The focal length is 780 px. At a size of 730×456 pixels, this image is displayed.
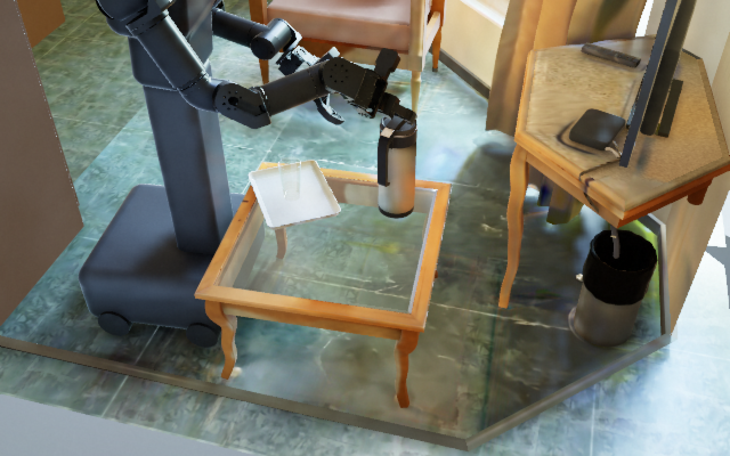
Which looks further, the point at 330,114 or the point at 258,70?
the point at 258,70

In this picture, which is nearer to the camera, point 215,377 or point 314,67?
point 314,67

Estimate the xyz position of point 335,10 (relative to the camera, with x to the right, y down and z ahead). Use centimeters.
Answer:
(-11.9, -88.8, 318.9)

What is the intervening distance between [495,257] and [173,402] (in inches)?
46.15

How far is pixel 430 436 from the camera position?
6.854ft

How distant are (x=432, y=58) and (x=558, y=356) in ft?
5.735

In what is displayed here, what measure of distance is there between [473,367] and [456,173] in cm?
96.6

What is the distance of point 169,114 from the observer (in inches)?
79.57

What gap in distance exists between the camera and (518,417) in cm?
213.3

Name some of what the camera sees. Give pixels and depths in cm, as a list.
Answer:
- black flat-screen tv (653,103): 189.7 cm
- clear drinking cup (293,178): 227.2 cm
- white tray (275,212): 229.6 cm
- dark remote control (602,51): 236.1 cm
- steel pitcher (394,157): 213.7 cm

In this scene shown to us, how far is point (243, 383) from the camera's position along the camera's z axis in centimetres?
229.1

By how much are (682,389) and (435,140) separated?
4.675ft

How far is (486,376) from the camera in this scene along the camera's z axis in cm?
230.6

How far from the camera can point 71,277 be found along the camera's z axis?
2.632m

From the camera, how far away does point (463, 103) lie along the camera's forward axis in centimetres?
345.9

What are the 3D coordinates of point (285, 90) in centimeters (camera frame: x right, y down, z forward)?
(-18.3, -31.7, 179.8)

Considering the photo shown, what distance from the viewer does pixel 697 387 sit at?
7.461 ft

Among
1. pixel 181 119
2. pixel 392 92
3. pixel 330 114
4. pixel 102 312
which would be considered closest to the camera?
pixel 181 119
